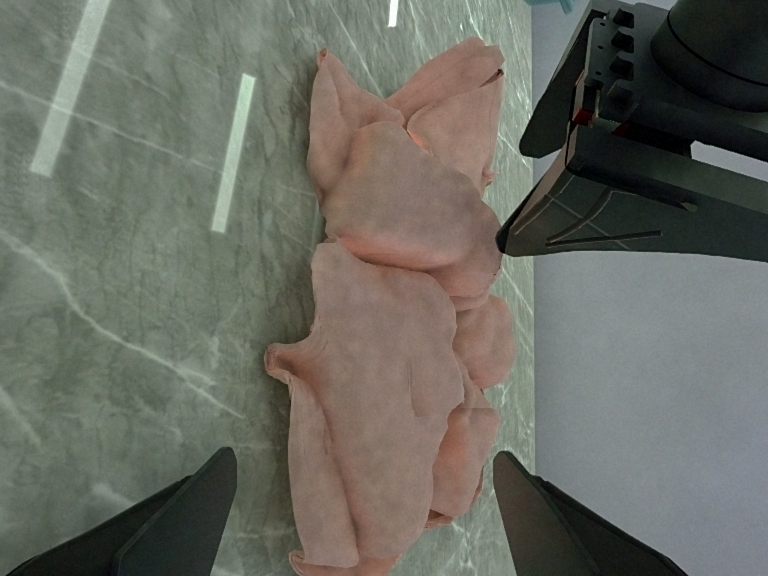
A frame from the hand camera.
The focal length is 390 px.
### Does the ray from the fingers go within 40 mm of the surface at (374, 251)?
Nope.

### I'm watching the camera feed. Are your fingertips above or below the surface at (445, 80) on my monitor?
Below.

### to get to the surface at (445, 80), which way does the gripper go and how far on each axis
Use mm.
Right 52 mm, then up 224 mm, then forward 155 mm.

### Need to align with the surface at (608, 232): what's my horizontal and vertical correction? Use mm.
Right 106 mm, then up 93 mm.

